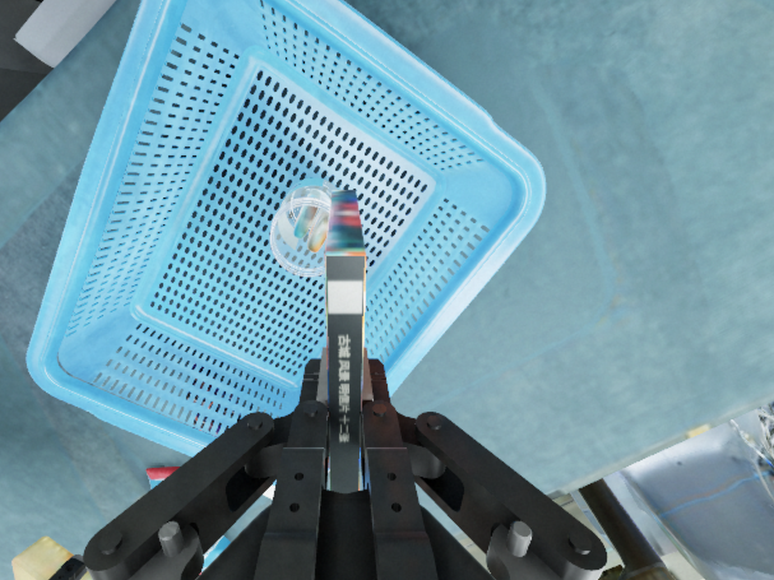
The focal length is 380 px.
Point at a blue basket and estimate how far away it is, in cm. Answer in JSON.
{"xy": [228, 14], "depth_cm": 24.8}
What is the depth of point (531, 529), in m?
0.097
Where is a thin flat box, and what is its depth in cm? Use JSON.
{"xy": [350, 363], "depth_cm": 13.1}
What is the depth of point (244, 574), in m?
0.089
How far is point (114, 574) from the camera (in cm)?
9.0
